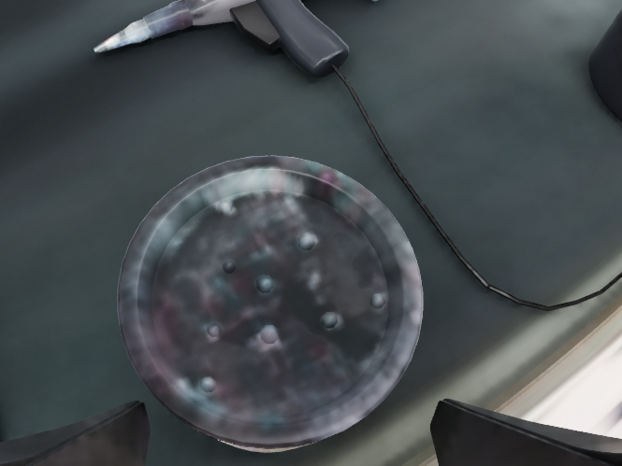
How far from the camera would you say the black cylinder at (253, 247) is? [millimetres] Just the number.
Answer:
133
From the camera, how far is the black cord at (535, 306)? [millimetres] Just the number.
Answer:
229
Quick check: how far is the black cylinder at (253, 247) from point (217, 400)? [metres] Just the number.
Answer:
0.038
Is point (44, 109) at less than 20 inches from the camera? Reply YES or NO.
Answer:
YES
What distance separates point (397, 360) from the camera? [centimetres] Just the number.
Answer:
11.8
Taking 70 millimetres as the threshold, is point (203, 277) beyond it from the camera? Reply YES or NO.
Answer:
YES
